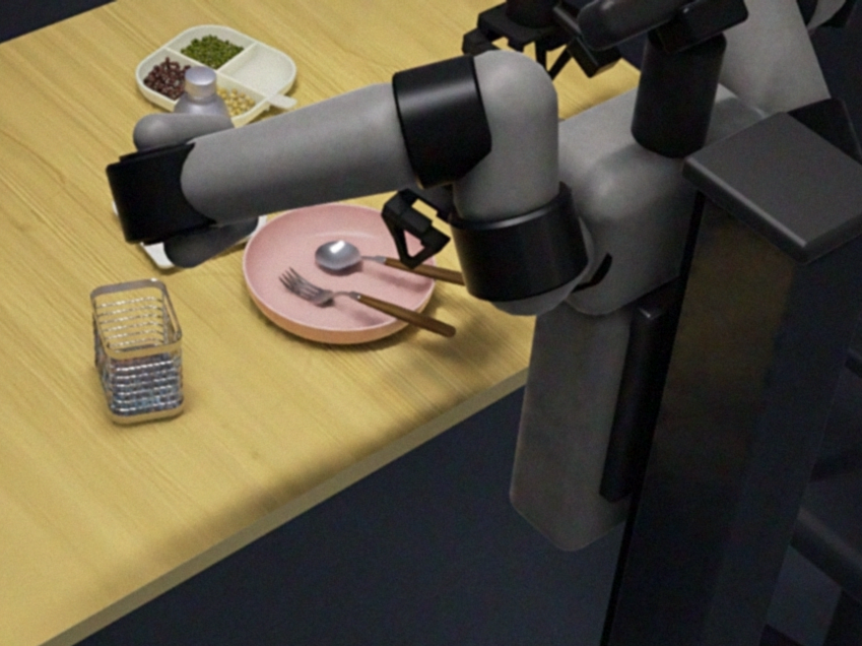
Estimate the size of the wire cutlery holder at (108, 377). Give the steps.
Real span ≈ 13.3 cm
Edge pixels: (133, 281), (143, 420)
Apparent span = sqrt((143 - 133)^2 + (420 - 281)^2) = 139 px
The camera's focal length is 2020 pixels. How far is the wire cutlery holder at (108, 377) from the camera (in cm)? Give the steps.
Distance = focal length * real span / apparent span = 2020 * 13.3 / 139 = 193.3 cm
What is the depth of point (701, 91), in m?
1.514
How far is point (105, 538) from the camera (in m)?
1.839
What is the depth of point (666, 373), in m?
1.643
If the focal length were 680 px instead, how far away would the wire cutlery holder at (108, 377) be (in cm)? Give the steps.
Distance = focal length * real span / apparent span = 680 * 13.3 / 139 = 65.1 cm
